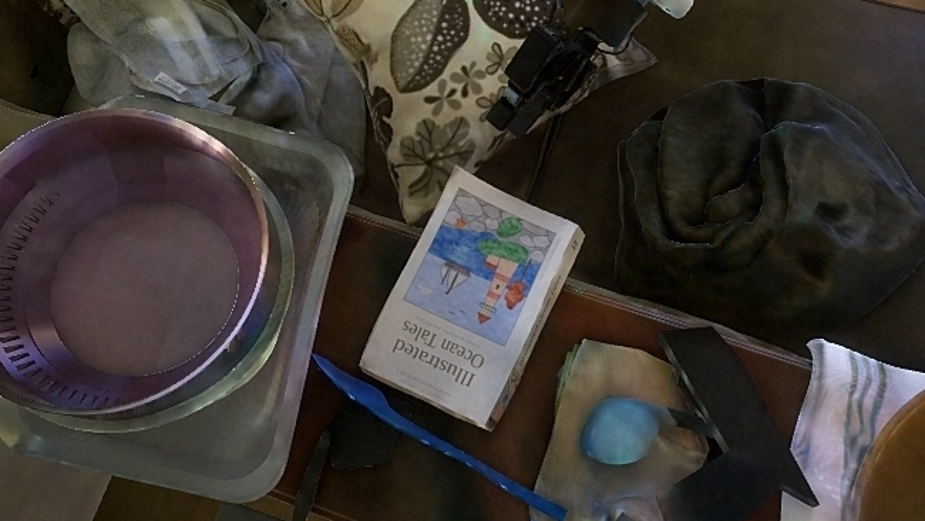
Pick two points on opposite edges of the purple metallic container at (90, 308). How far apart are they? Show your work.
True size ≈ 23.0 cm
Edges: (85, 418), (133, 108)
Apparent size = sqrt((133 - 85)^2 + (418 - 108)^2) = 314 px
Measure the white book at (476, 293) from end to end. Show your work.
True size ≈ 19.9 cm
Edges: (424, 399), (522, 200)
Apparent size = sqrt((522 - 424)^2 + (399 - 200)^2) = 222 px
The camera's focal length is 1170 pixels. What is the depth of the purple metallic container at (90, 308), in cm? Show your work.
Depth = focal length * true size / apparent size = 1170 * 23.0 / 314 = 85.7 cm
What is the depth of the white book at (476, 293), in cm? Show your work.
Depth = focal length * true size / apparent size = 1170 * 19.9 / 222 = 104.9 cm
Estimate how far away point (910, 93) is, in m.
1.753
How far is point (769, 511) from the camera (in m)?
0.974
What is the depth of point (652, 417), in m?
0.979
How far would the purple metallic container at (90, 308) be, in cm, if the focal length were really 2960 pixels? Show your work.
Depth = focal length * true size / apparent size = 2960 * 23.0 / 314 = 216.8 cm
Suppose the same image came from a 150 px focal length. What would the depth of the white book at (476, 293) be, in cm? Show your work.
Depth = focal length * true size / apparent size = 150 * 19.9 / 222 = 13.4 cm
